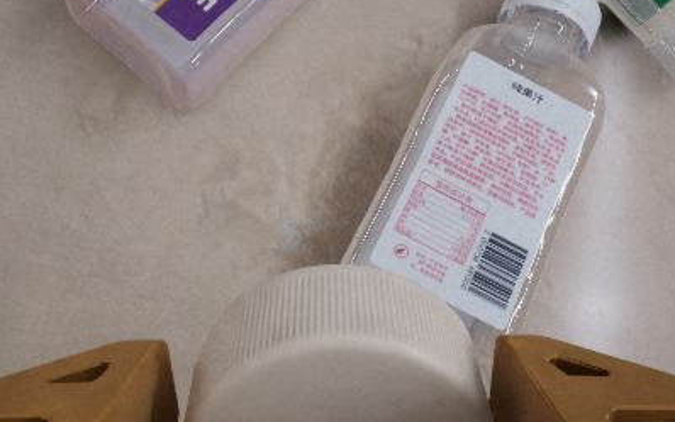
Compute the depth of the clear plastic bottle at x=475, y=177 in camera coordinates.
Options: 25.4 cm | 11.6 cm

25.4 cm

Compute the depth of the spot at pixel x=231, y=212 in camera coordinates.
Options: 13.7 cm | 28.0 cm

28.0 cm

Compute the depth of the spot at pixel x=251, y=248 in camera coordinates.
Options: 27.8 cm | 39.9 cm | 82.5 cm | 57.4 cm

27.8 cm

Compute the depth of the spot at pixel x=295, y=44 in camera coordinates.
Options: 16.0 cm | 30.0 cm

30.0 cm

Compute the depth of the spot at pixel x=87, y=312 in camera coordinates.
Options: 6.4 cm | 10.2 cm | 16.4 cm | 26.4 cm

26.4 cm

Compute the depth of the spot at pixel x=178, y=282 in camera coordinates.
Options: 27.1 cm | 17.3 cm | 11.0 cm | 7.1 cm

27.1 cm

